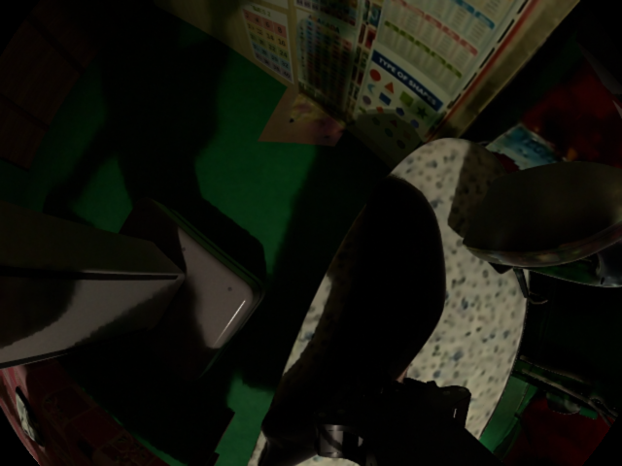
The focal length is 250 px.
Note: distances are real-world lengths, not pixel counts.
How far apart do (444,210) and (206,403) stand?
1159 millimetres

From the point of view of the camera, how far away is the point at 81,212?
3.234ft

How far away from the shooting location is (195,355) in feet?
1.98

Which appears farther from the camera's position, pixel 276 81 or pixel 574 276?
pixel 276 81

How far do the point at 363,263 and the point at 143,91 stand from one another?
5.497 feet

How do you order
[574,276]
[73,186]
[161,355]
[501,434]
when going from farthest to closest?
[73,186] > [501,434] > [161,355] > [574,276]

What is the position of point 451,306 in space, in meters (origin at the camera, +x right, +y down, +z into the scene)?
(0.162, 0.085, 0.244)

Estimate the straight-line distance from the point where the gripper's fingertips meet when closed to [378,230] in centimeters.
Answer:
12.3

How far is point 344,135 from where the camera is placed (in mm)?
1028

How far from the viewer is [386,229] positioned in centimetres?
20.4

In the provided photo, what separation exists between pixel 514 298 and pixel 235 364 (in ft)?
3.19

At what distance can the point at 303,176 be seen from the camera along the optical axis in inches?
39.27

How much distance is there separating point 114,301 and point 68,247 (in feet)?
0.52

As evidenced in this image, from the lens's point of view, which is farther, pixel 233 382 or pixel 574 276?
pixel 233 382

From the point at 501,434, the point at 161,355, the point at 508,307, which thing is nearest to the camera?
the point at 508,307

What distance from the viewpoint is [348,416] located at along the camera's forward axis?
96 millimetres

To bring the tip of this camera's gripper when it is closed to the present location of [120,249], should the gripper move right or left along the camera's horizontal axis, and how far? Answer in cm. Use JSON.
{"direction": "left", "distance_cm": 45.7}

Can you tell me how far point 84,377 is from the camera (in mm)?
832

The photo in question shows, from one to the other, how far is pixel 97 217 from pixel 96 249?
0.99 m

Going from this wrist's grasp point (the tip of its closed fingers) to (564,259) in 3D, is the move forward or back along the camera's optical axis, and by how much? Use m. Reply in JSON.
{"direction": "back", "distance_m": 0.050}

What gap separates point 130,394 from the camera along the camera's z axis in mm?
834

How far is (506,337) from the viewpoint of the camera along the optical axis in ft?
0.76

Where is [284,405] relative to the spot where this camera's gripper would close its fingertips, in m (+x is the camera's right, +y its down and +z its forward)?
(-0.071, 0.060, 0.040)

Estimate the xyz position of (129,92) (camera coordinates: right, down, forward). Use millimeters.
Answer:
(-1177, -912, 1109)

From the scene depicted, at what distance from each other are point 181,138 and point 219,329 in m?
0.93

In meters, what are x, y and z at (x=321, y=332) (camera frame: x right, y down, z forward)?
(0.011, 0.106, 0.247)

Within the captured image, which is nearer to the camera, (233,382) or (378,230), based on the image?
(378,230)
